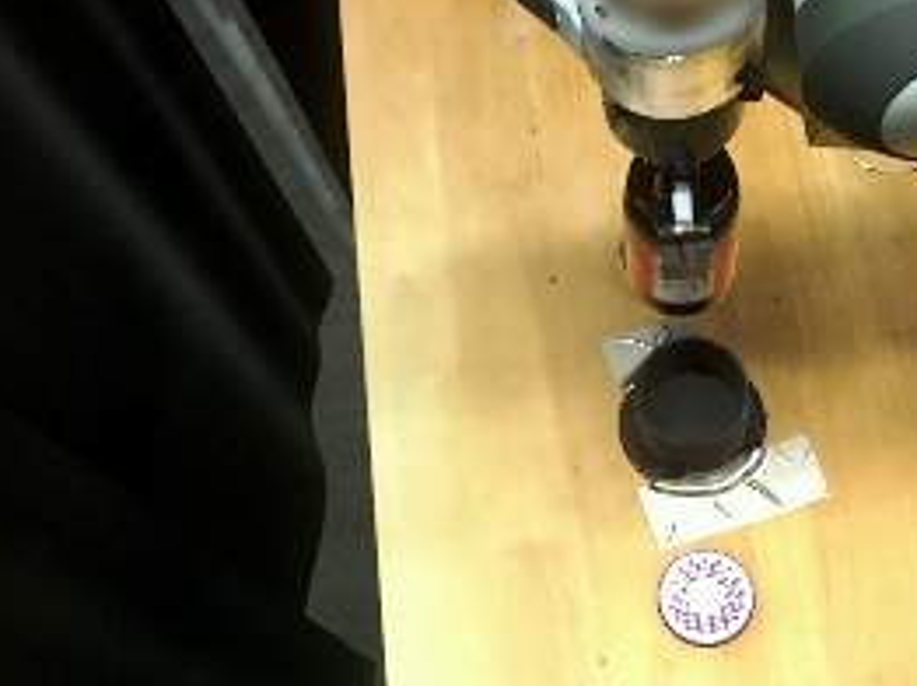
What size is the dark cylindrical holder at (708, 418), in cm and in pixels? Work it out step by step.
Real size: about 10.5 cm
Edge pixels: (619, 441), (746, 378)
Size in the image = sqrt((746 - 619)^2 + (441 - 378)^2) = 142 px
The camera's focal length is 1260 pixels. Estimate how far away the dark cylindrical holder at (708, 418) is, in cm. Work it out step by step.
Depth = focal length * real size / size in the image = 1260 * 10.5 / 142 = 93.2 cm
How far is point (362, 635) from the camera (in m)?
1.75
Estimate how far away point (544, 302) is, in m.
0.95
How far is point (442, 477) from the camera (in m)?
0.91
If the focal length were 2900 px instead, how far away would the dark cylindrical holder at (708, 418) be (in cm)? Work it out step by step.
Depth = focal length * real size / size in the image = 2900 * 10.5 / 142 = 214.4 cm
